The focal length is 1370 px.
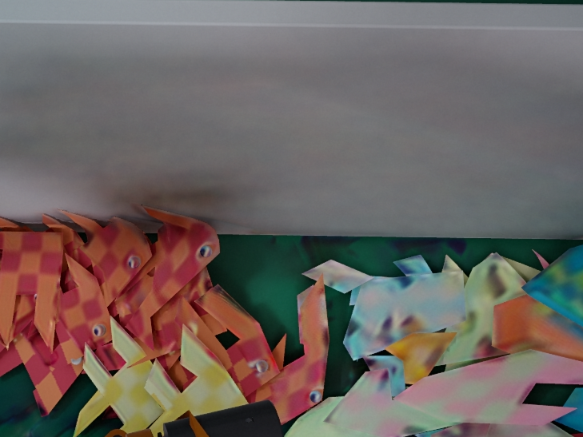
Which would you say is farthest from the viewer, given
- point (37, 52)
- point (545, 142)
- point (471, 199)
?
point (471, 199)

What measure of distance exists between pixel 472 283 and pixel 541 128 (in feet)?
0.922

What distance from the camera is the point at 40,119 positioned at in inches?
42.57

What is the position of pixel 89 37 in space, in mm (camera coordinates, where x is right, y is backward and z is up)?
(-139, -943, 124)

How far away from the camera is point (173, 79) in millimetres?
1006

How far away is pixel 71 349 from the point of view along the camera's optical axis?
1301 mm

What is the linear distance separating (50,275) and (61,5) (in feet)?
1.439

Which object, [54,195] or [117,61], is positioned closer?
[117,61]

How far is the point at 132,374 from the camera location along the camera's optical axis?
4.233ft

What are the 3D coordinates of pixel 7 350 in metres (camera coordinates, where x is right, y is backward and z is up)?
(-0.272, -1.310, -0.126)

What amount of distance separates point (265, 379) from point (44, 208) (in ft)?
0.859

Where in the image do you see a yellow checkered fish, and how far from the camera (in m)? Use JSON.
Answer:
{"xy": [131, 404], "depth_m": 1.288}

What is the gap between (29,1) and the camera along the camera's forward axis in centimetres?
92.7

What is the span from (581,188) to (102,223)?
1.490ft

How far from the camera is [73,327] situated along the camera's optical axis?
1.303m

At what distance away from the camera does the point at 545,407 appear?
1288 mm

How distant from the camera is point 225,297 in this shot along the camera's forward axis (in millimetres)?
1294

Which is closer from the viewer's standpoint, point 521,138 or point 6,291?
point 521,138
